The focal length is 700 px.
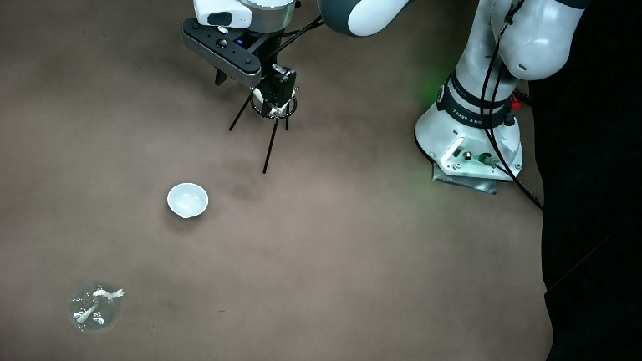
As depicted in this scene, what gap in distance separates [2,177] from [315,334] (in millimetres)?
572

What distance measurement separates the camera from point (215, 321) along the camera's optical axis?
1.086 m

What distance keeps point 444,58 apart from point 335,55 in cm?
25.3

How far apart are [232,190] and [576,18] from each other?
24.62 inches

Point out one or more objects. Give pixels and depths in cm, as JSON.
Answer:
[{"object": "white bowl", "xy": [187, 201], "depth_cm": 119.1}, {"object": "clear container", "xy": [91, 302], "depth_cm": 97.8}]

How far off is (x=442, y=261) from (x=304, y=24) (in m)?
0.605

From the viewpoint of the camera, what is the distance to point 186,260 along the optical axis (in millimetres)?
1134

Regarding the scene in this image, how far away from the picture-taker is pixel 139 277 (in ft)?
3.607

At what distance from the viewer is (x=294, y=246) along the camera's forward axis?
1.193m

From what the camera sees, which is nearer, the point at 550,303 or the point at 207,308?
the point at 207,308

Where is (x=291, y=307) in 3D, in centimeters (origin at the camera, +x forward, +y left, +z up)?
(112.8, 4.8, -20.4)

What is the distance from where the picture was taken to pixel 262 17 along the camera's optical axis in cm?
88.7

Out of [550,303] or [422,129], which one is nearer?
[550,303]

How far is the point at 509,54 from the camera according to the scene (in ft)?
3.512

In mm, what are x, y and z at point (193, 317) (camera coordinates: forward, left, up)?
(1082, 197, -211)

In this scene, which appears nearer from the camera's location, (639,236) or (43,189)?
(639,236)

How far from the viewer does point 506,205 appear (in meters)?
1.349

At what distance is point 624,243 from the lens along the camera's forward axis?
105.0cm
